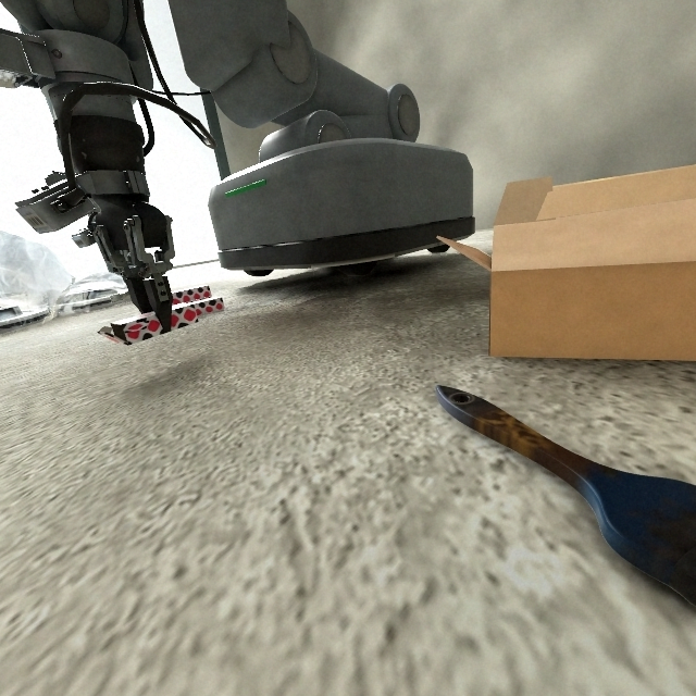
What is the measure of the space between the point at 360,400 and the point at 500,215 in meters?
0.147

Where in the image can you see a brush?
(639,507)

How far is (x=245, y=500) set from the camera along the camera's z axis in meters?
0.162

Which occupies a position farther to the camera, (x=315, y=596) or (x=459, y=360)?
(x=459, y=360)

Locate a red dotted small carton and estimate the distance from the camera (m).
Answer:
(147, 328), 0.355 m

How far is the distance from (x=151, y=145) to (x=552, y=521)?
1.455 feet

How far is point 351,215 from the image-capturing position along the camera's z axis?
1.952 ft

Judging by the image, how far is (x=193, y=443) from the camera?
8.53 inches

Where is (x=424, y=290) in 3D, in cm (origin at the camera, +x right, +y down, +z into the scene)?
(13.4, -10.0, 57.9)

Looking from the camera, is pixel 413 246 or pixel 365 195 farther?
pixel 413 246

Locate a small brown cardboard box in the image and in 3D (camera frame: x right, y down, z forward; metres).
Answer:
[611, 239], at (0.156, -0.064, 0.196)

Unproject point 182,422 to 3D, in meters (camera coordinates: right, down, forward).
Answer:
(-0.123, 0.055, 0.245)

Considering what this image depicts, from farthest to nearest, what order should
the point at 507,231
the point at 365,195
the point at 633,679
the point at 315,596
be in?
the point at 365,195, the point at 507,231, the point at 315,596, the point at 633,679

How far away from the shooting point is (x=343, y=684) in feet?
0.302

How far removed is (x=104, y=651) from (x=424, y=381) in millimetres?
217

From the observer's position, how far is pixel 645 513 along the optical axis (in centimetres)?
11.6

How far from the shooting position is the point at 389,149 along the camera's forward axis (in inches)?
23.63

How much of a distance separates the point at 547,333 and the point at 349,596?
0.237 metres

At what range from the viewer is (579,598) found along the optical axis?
0.104m

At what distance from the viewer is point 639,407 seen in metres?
0.192
